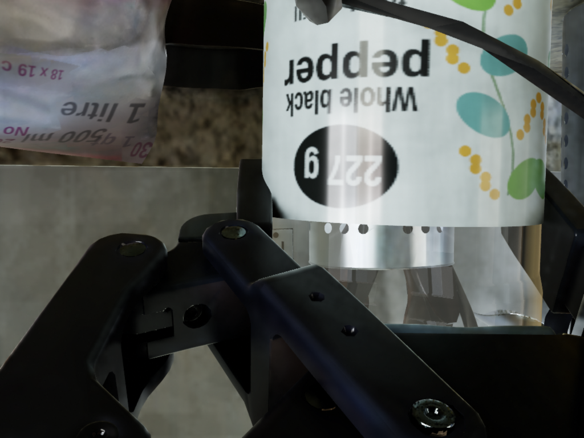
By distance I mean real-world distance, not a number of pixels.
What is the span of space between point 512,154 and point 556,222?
0.024 metres

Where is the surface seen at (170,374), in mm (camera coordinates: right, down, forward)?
(-109, 139, 563)

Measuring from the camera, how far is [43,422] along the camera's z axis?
0.251ft

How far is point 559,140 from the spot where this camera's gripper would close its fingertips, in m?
0.525

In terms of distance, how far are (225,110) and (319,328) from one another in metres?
0.476

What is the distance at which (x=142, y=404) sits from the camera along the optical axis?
11.4 cm

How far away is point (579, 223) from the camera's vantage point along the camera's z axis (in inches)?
5.27

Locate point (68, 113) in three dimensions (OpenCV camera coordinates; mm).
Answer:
(-121, -57, 342)

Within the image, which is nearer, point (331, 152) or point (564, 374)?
point (564, 374)

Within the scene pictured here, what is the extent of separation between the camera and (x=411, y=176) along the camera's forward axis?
0.399ft

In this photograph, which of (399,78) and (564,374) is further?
(399,78)

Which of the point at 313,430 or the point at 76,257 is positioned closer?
the point at 313,430

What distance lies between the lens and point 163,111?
534 millimetres

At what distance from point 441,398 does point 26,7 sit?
0.279 meters

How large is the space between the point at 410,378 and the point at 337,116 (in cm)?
6.1

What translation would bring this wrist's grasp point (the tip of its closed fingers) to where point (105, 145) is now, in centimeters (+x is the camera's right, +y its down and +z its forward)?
(-14.3, -3.8, 22.4)

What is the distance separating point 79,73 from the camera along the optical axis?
32.0 cm

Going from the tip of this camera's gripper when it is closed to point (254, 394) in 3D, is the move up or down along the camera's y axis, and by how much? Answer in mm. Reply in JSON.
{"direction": "down", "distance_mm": 39}

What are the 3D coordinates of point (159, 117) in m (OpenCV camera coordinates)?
(-0.112, -0.086, 0.534)

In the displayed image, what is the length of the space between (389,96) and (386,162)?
1.3 centimetres

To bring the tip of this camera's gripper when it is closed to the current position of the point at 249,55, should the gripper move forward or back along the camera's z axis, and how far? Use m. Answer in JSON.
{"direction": "forward", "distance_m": 0.351}

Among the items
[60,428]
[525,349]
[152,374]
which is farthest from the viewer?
[152,374]

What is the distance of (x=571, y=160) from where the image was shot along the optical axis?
418 millimetres

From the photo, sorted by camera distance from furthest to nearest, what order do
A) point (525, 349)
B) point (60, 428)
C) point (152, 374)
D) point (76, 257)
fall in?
point (76, 257)
point (152, 374)
point (525, 349)
point (60, 428)

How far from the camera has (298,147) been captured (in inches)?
5.21

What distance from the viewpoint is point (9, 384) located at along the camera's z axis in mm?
82
